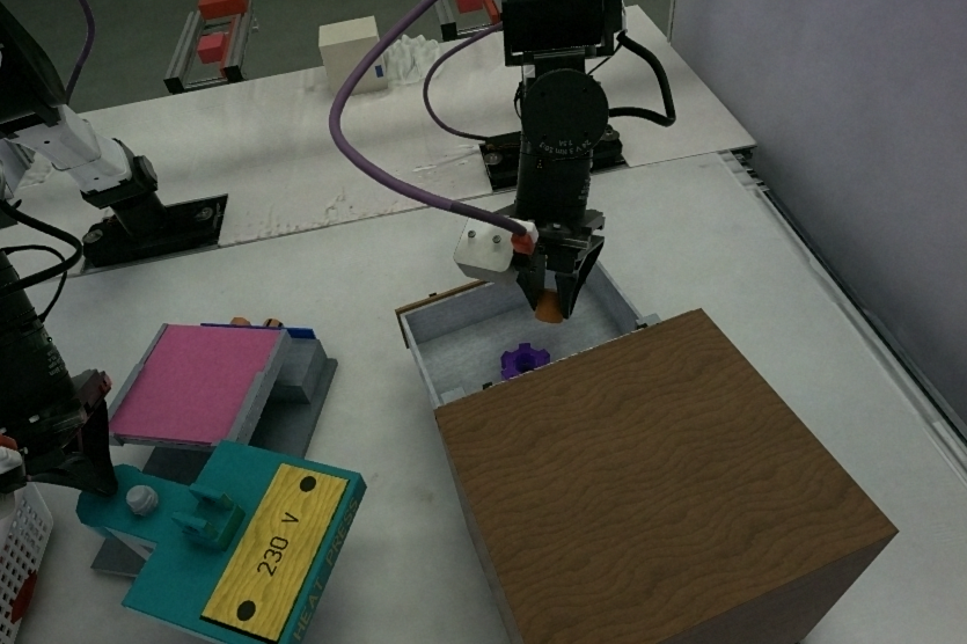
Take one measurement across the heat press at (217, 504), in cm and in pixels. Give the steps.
Actual size ≈ 27.7 cm
Opposite edges: (166, 625), (289, 334)
Size in pixels = sqrt((289 - 166)^2 + (625 - 334)^2) = 316 px
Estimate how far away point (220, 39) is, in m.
1.375
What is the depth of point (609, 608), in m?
0.342
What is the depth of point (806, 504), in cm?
36.5
